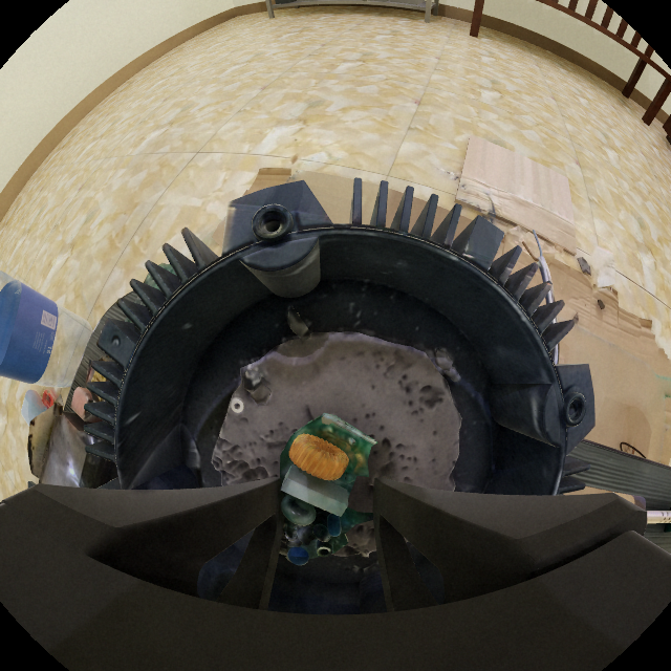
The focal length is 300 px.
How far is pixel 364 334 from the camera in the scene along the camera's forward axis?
0.11 meters

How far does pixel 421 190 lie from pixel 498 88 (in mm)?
735

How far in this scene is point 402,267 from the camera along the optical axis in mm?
93

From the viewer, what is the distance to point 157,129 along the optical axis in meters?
0.69

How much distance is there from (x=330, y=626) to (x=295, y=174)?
613 millimetres

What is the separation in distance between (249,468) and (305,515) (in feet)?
0.14

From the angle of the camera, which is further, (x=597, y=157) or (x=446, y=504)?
(x=597, y=157)

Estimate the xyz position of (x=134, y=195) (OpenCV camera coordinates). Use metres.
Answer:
(-0.520, -0.362, 0.580)

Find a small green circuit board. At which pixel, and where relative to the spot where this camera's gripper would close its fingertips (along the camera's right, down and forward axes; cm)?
[320,514], offset (-0.3, 0.5, -0.4)

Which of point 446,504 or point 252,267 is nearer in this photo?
point 446,504

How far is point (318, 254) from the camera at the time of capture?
8.7 cm

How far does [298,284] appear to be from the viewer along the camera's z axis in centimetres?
9.7

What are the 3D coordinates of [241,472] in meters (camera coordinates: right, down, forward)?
(-0.037, 0.055, 0.105)

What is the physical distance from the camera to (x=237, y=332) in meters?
0.11

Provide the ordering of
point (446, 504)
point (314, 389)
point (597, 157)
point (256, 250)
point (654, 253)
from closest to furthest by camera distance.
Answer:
1. point (446, 504)
2. point (256, 250)
3. point (314, 389)
4. point (654, 253)
5. point (597, 157)

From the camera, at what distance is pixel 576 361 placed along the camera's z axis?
0.38m

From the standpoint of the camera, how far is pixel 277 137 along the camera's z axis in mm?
589

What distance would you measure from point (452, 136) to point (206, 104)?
2.582 feet

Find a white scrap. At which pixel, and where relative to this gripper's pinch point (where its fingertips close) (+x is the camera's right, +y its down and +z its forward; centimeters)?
[602, 266], offset (56.7, -19.8, 34.4)
